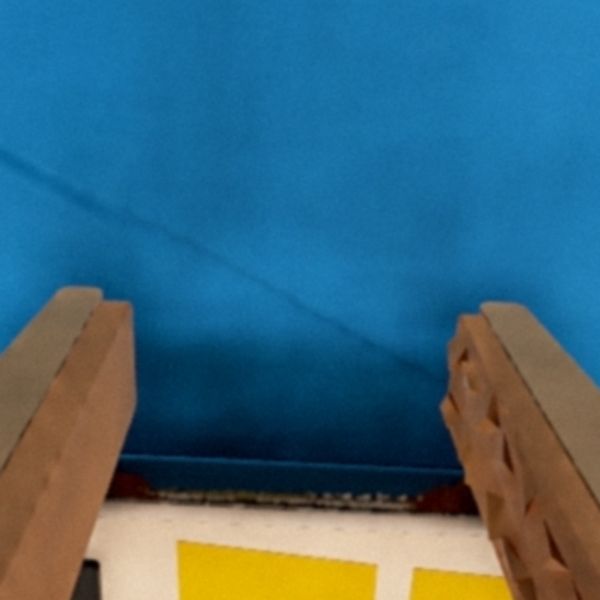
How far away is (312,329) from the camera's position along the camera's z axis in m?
0.078

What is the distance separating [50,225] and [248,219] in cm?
2.3

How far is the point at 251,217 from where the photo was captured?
0.071m

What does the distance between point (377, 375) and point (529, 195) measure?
28 mm

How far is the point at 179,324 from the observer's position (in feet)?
0.255

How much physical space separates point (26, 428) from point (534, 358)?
4.0cm

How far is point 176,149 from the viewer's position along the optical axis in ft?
0.218

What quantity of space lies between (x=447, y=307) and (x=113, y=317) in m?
0.038

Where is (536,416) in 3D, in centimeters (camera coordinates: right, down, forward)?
(1.7, 0.8, 5.0)

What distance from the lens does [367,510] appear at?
0.216ft

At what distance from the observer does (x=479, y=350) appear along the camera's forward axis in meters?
0.058

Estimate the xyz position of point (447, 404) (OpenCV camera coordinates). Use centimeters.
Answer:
(1.4, 0.9, 6.6)

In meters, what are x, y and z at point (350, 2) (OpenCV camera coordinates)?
(0.005, -0.030, 0.060)

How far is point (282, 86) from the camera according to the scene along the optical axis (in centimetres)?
6.4

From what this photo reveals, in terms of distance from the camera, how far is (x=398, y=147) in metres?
0.067

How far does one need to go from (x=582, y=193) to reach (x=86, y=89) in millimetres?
54

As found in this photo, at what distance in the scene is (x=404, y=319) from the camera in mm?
77
